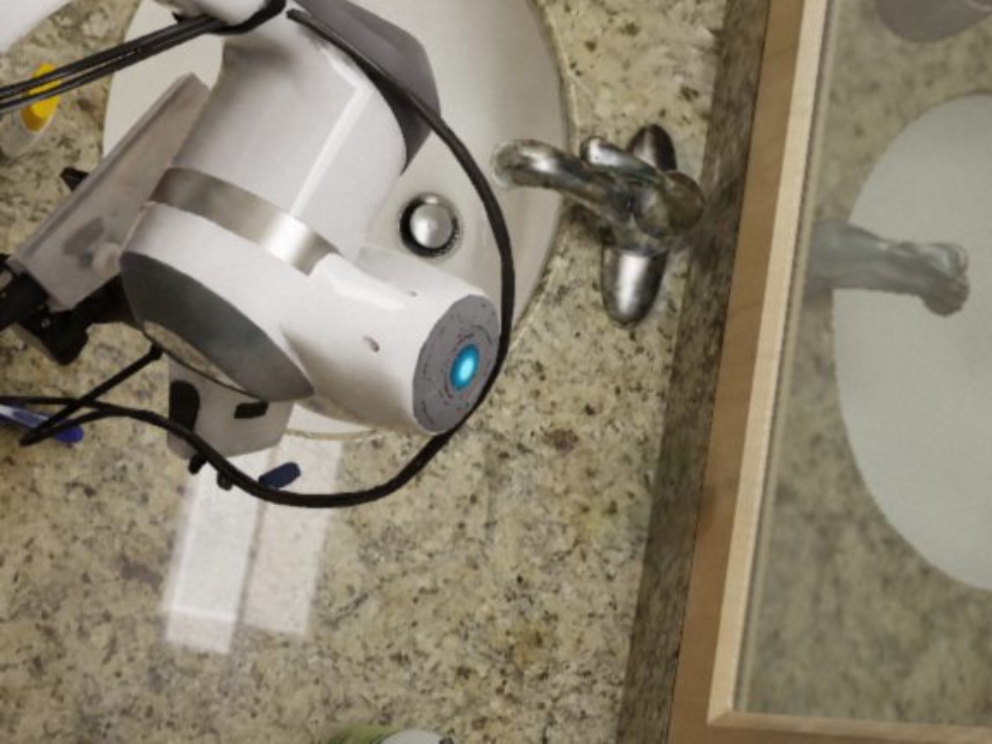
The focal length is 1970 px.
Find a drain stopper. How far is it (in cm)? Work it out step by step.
Location: (427, 228)
Edge pixels: (415, 211), (445, 241)
Size in pixels = sqrt((445 - 415)^2 + (241 - 211)^2) = 42 px
Real size ≈ 3.5 cm
Depth = focal length * real size / size in pixels = 1970 * 3.5 / 42 = 164.2 cm
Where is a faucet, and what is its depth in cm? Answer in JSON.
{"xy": [557, 171], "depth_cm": 139.3}
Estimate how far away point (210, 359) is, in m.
0.874
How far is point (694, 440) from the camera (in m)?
1.420
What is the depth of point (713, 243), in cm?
147.8
